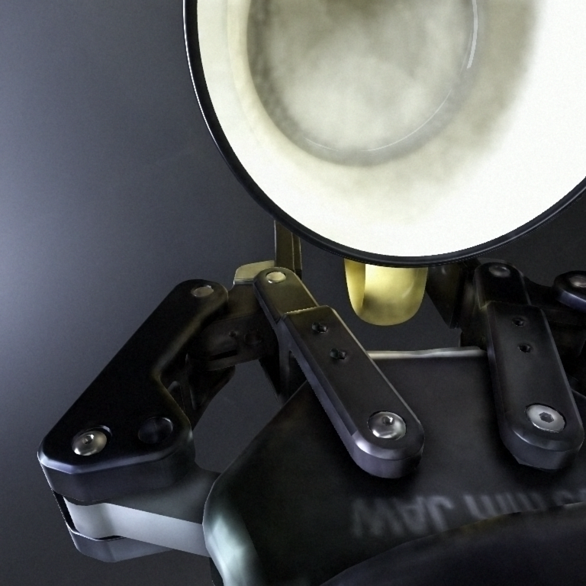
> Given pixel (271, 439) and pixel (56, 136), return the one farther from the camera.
Pixel (56, 136).
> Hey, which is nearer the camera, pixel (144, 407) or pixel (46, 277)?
Pixel (144, 407).
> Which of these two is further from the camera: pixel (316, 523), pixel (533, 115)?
Pixel (533, 115).
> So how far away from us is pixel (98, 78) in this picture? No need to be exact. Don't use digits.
Seventeen centimetres.
